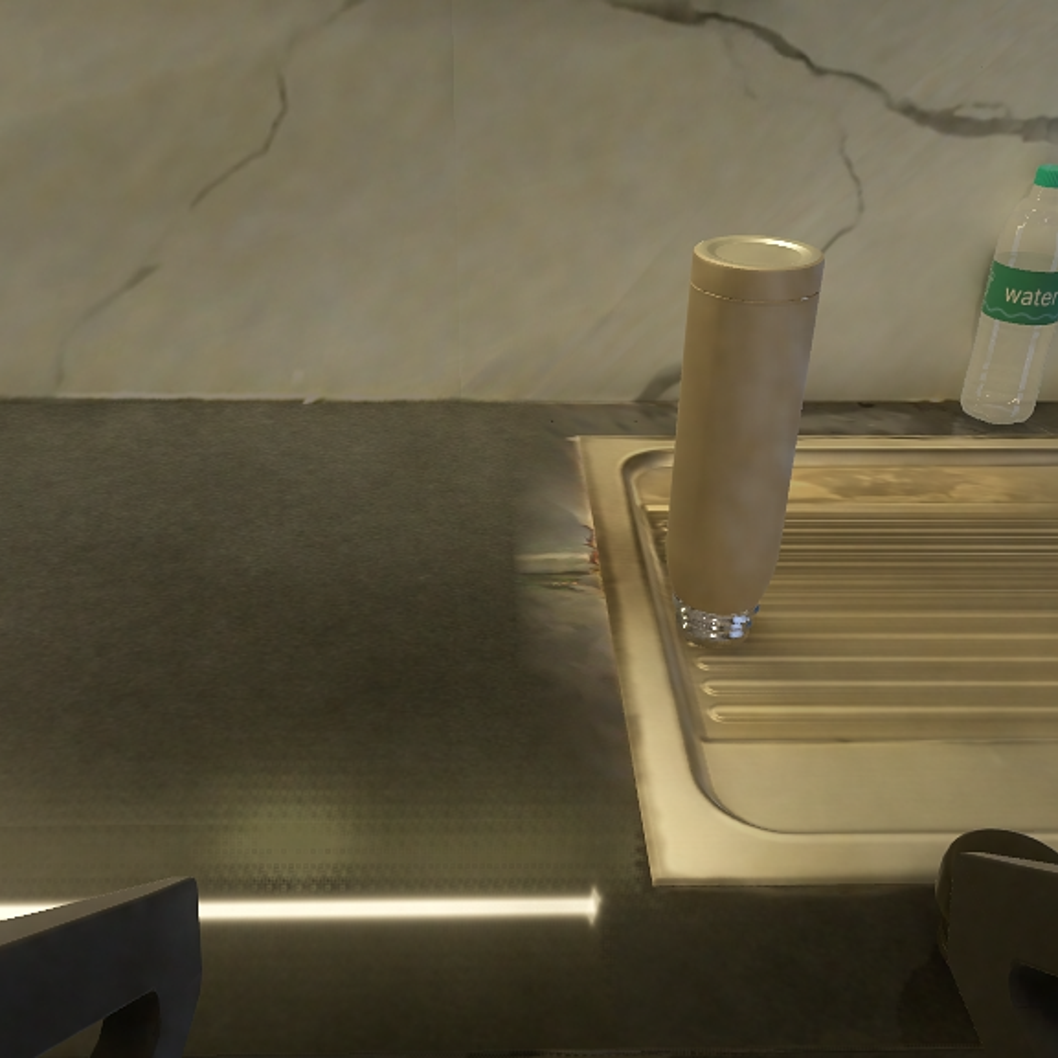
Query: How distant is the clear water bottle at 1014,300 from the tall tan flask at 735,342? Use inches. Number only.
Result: 17.0
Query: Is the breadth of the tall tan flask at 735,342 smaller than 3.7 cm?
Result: no
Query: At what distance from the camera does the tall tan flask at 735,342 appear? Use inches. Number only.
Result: 20.6
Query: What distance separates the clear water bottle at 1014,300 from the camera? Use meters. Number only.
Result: 0.828
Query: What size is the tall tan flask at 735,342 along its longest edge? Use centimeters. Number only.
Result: 23.8
